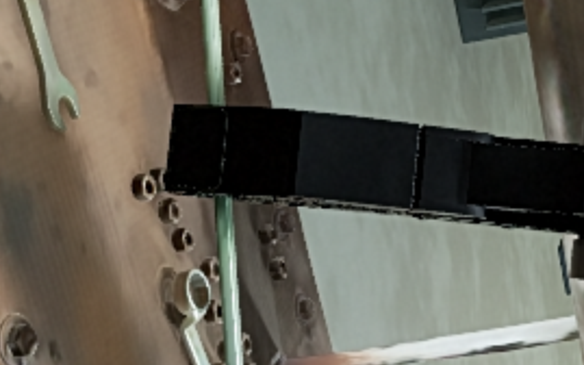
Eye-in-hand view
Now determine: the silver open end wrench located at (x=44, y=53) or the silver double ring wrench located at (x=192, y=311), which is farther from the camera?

silver double ring wrench

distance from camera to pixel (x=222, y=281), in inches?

13.0

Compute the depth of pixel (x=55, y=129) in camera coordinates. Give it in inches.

21.5

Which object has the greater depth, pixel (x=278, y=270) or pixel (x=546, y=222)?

pixel (x=278, y=270)

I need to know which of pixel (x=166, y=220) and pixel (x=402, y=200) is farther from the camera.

pixel (x=166, y=220)

